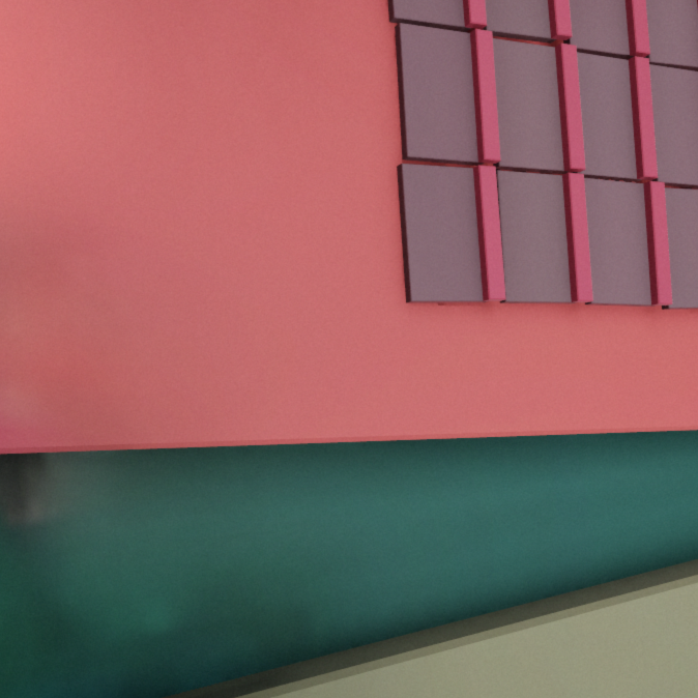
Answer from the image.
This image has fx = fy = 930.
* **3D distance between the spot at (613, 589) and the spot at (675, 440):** 5 cm
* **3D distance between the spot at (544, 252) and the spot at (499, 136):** 3 cm
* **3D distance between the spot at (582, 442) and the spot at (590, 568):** 3 cm
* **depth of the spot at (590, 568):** 24 cm
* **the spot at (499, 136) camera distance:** 21 cm
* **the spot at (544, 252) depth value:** 21 cm
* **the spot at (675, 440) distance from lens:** 26 cm
